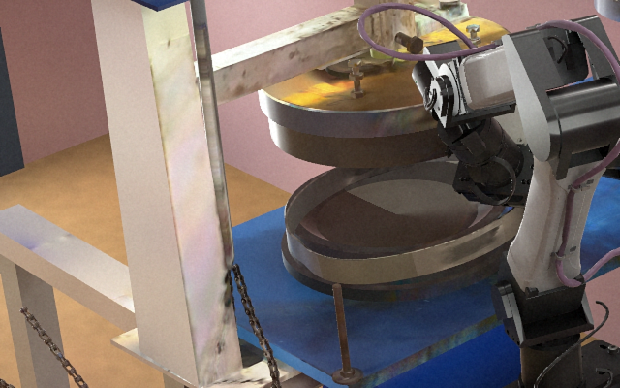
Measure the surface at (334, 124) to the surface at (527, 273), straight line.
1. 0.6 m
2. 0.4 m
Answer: 2
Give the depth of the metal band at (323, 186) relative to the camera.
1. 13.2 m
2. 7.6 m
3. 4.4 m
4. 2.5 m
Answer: 4
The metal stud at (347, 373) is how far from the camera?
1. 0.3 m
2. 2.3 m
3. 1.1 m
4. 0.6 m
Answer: 2
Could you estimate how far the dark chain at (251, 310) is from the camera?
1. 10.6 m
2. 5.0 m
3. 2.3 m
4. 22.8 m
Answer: 3
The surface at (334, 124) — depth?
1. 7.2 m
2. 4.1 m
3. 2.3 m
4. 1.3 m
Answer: 3
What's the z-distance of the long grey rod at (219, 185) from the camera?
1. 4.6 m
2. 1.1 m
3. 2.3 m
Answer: 3
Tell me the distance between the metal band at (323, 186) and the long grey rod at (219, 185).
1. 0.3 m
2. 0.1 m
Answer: 1
